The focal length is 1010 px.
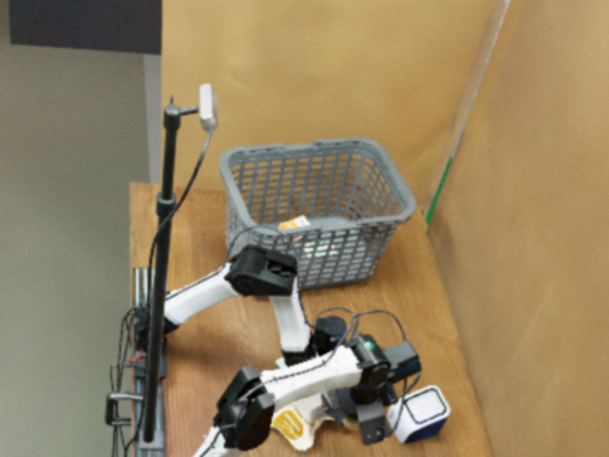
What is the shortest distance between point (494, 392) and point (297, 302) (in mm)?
537

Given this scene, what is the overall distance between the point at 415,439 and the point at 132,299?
0.750m

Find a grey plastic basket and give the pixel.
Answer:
[347, 269]

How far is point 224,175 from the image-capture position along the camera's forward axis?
237.1cm

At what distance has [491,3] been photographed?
7.930 ft

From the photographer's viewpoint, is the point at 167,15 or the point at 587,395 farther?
the point at 167,15

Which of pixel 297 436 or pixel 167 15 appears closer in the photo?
pixel 297 436

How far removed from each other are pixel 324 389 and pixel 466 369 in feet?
2.528

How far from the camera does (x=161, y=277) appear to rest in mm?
1759

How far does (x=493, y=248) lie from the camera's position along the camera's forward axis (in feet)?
7.660

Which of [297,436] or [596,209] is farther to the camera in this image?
[297,436]

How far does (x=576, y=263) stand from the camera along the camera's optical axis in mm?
1933

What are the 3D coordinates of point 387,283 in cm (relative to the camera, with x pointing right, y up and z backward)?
(21.5, -14.1, -261.3)

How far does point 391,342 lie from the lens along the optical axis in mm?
2467

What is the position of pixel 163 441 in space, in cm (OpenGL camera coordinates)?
(-29.8, -44.9, -211.8)

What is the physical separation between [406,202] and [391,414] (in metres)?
0.514

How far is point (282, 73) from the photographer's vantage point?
8.226ft

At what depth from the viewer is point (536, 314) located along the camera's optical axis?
82.56 inches
